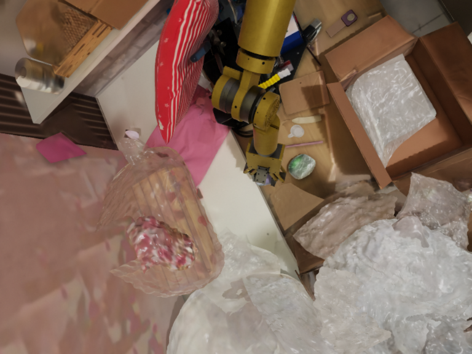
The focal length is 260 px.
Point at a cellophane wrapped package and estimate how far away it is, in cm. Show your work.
Position in the image: (183, 233)
Endpoints: (125, 166), (181, 294)
Size in pixels = √((181 − 125)² + (294 − 166)²) = 140 px
True size ≈ 45.8 cm
Depth = focal length × true size / size in pixels = 260 × 45.8 / 140 = 85.1 cm
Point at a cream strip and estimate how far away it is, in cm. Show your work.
Position in the image: (313, 118)
Endpoints: (292, 121), (320, 117)
Size in pixels = √((320 − 292)² + (121 − 117)²) = 28 px
True size ≈ 8.4 cm
Depth = focal length × true size / size in pixels = 260 × 8.4 / 28 = 78.0 cm
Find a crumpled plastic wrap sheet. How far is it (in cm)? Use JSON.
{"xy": [335, 286], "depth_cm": 54.1}
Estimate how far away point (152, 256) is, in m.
0.692
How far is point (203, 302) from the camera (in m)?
0.810
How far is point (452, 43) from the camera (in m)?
0.583
